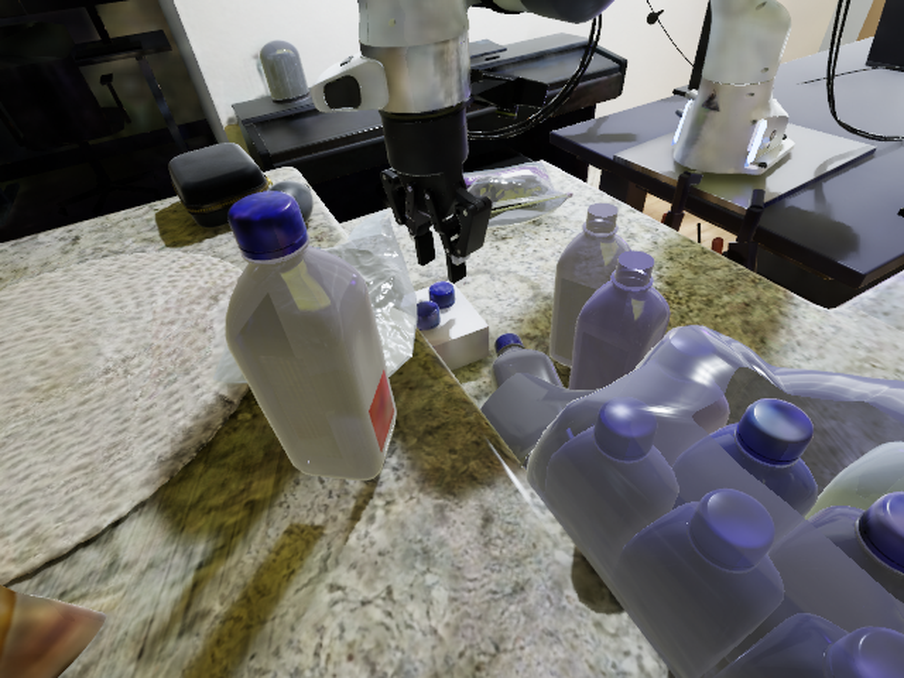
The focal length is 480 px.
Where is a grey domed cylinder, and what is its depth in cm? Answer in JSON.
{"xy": [283, 72], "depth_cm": 150.4}
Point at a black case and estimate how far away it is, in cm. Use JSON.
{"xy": [206, 184], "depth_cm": 54.5}
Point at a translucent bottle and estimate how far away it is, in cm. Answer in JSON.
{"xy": [328, 324], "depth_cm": 22.1}
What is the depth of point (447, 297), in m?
0.533
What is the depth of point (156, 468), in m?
0.322
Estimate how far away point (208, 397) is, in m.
0.366
